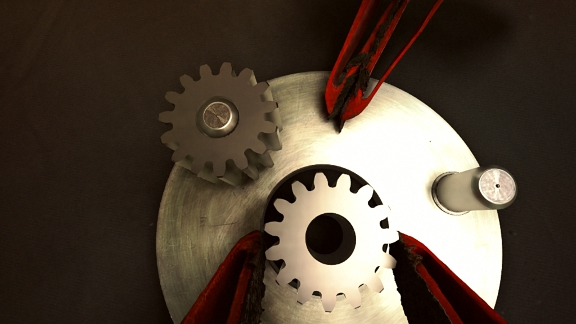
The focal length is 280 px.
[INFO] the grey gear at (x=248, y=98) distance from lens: 3.8 inches.
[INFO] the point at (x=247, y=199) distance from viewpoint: 4.5 inches.
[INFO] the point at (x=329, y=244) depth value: 4.6 inches.
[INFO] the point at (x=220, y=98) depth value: 3.9 inches.
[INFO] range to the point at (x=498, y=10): 5.3 inches.
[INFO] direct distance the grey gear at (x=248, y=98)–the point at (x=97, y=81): 3.6 inches.
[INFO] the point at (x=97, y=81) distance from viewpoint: 5.4 inches.
